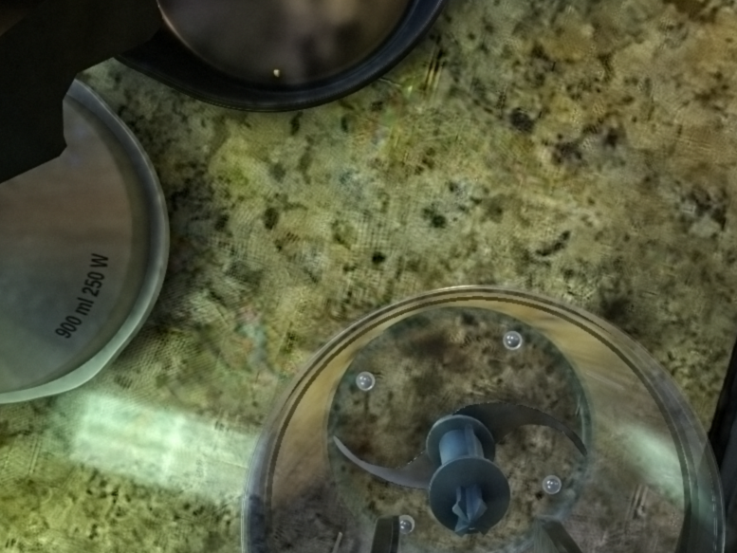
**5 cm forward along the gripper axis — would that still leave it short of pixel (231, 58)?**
yes

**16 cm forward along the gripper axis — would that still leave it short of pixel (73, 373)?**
no

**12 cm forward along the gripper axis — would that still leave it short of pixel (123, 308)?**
no

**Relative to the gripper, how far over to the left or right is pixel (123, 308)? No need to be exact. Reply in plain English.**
In the left-right direction, pixel (123, 308) is displaced from the claw by 0.13 m left.

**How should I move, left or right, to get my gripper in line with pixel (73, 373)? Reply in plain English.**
For alignment with pixel (73, 373), the direction of travel is left.

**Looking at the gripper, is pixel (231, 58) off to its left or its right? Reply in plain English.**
From the hand's current position, pixel (231, 58) is to the left.

